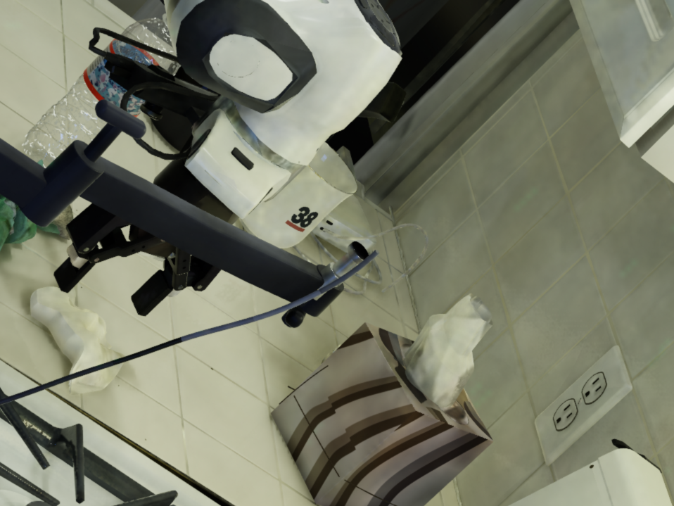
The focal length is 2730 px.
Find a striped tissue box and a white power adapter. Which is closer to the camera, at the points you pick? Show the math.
Striped tissue box: at (366, 473), depth ~ 237.9 cm
White power adapter: at (339, 231), depth ~ 281.1 cm
Compare the depths: 237.9 < 281.1
Answer: striped tissue box
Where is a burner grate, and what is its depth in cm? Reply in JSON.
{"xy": [131, 490], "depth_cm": 217.4}
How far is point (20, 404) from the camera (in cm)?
215.0
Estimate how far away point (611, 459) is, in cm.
227.1
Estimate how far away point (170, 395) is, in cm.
233.2
